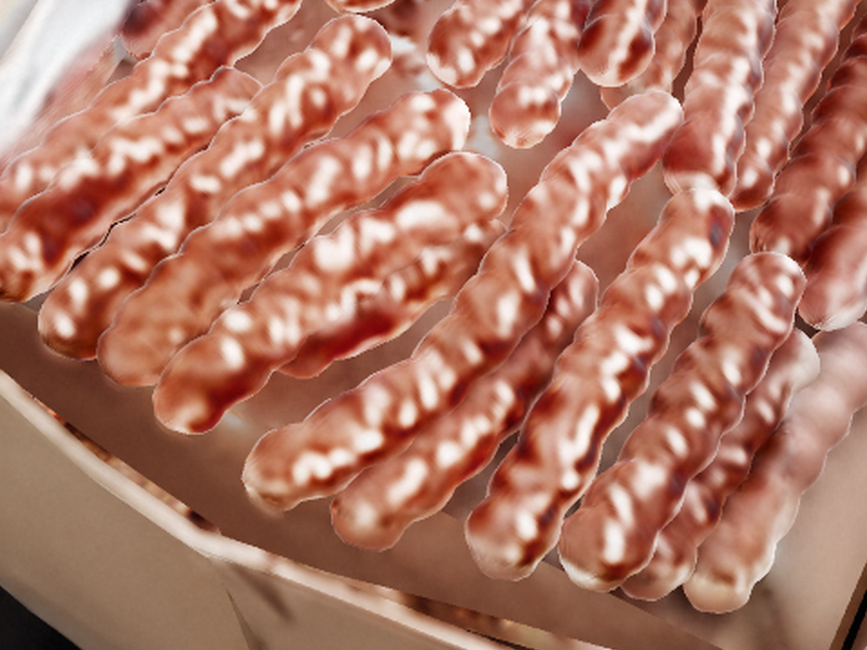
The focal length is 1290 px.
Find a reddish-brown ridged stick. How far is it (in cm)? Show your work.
Pixel: (730, 98)
Opposite edges: (696, 46), (761, 62)
Span in pixels = √((761 − 696)² + (62 − 46)²) = 67 px
Actual span ≈ 1.7 cm
Distance = focal length × actual span ÷ span in pixels = 1290 × 1.7 ÷ 67 = 32.7 cm
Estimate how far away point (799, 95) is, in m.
0.317
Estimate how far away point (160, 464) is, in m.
0.359
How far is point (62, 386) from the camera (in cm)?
34.9
